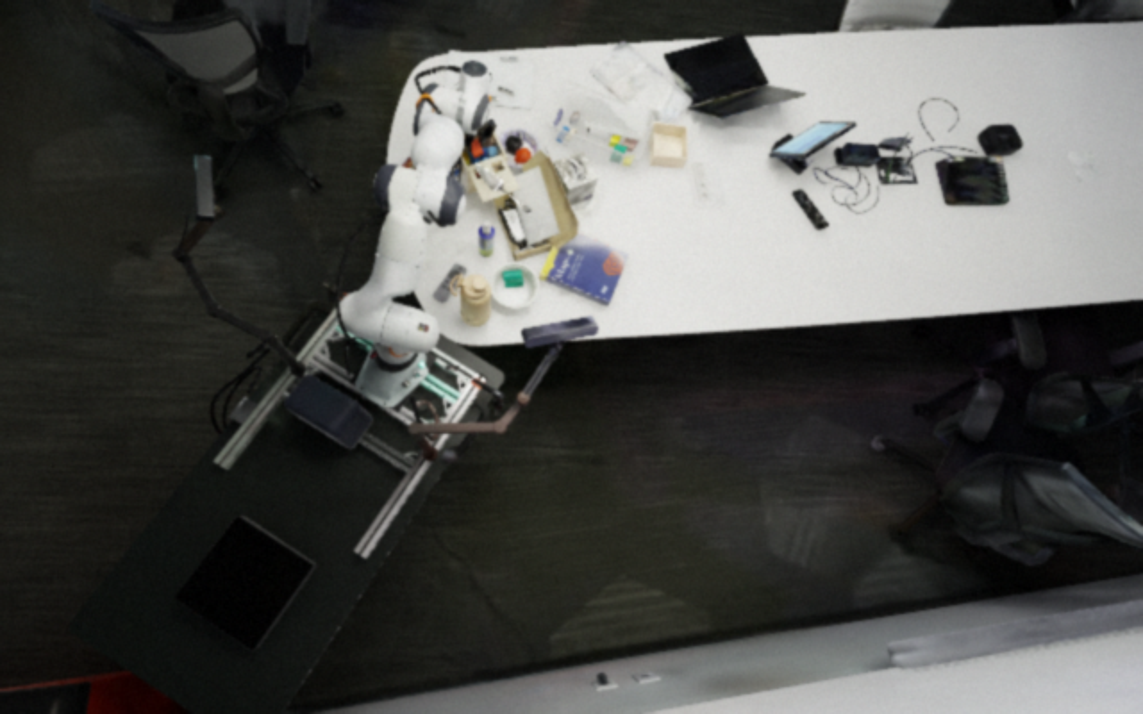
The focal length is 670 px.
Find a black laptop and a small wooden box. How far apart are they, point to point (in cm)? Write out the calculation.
Black laptop: pixel (700, 79), depth: about 245.6 cm
Small wooden box: pixel (675, 143), depth: about 237.6 cm
Gap across the image: about 28.2 cm
Depth gap = 245.6 - 237.6 = 8.0 cm
Distance = sqrt(gap across the image^2 + depth gap^2) = sqrt(28.2^2 + 8.0^2) = 29.3 cm
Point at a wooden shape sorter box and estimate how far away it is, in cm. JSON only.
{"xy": [475, 181], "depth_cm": 209.2}
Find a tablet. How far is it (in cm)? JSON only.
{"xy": [792, 147], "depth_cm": 230.8}
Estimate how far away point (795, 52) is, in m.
2.57
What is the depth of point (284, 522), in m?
1.86
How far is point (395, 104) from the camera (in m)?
3.15
